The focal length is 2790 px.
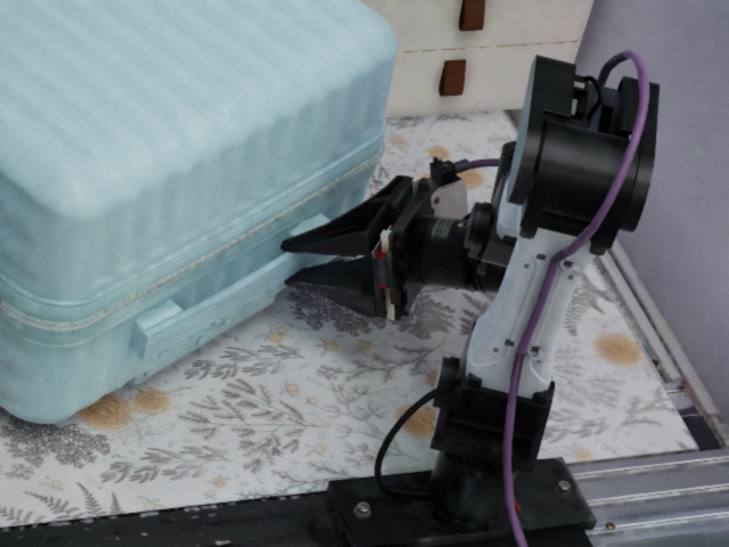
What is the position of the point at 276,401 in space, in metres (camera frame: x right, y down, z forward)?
(-0.072, 0.104, 2.266)

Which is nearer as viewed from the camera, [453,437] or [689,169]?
[453,437]

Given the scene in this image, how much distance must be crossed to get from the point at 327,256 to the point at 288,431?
0.628 feet

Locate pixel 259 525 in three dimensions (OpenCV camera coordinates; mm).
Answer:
(-81, 195, 2157)

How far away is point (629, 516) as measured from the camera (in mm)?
2251

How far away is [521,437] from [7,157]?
1.458 ft

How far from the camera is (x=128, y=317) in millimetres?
2148

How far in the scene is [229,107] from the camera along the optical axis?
214.1 cm

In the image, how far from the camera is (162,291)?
216.6 cm

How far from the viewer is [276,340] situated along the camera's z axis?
2.322m

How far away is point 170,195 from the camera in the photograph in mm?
2105

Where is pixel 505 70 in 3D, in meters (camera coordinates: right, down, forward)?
(0.131, -0.189, 2.594)

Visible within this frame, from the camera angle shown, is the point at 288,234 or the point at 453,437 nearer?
the point at 453,437

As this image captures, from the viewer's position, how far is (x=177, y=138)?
6.893 ft

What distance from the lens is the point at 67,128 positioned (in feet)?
6.806

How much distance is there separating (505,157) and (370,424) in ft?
0.796

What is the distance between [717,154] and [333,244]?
14.99 inches

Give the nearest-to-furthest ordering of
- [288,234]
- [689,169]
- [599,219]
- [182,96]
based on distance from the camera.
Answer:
1. [599,219]
2. [182,96]
3. [288,234]
4. [689,169]

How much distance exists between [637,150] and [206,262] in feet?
1.394

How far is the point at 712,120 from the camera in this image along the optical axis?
2422 mm

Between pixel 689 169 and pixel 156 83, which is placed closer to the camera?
pixel 156 83

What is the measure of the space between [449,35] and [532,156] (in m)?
0.651

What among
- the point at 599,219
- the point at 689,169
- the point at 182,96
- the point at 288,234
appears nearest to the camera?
the point at 599,219
